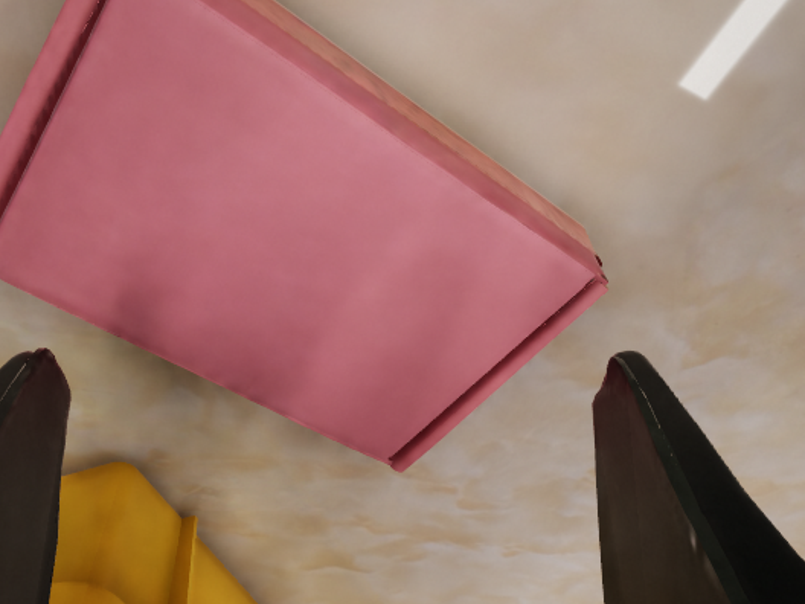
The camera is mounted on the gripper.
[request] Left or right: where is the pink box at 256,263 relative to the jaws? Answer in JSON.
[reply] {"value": "left"}
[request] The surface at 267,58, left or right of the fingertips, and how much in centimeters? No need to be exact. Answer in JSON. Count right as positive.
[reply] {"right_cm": -1}
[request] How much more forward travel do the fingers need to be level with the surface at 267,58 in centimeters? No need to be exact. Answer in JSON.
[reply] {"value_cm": 4}
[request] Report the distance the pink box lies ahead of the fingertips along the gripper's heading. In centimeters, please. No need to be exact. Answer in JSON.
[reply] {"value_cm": 4}
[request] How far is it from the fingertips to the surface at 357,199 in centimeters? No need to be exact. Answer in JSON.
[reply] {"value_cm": 5}
